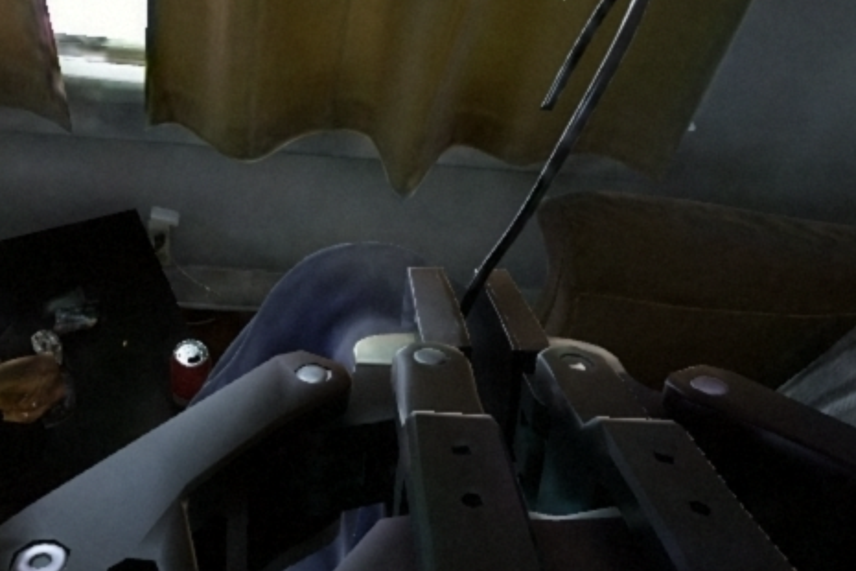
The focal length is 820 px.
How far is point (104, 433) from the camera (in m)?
1.369
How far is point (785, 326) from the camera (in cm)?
153.1
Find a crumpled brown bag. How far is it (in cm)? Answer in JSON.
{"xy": [35, 384], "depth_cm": 132.8}
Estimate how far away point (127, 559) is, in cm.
8.3
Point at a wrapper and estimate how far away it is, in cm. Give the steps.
Location: (80, 310)
Opposite edges: (55, 320), (98, 313)
Size in the image = √((98 − 55)² + (320 − 313)²) = 44 px
Real size ≈ 7.6 cm
Distance from the camera = focal length × real size ÷ size in the image = 820 × 7.6 ÷ 44 = 141.6 cm
